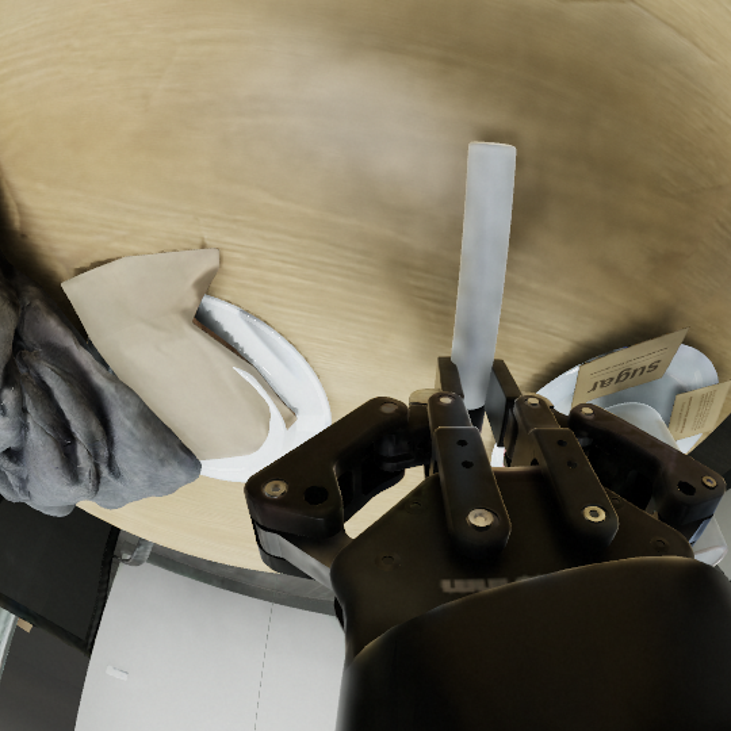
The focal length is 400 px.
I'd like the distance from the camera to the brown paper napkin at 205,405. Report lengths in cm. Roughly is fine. It's 24 centimetres away.
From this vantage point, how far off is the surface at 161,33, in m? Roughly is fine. Around 0.12 metres.
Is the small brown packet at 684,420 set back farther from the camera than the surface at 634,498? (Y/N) Y
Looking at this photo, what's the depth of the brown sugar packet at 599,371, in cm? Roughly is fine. Approximately 21 centimetres.
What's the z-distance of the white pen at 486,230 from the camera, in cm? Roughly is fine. It's about 12 centimetres away.
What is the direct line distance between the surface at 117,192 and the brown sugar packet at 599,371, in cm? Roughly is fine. About 28 centimetres apart.
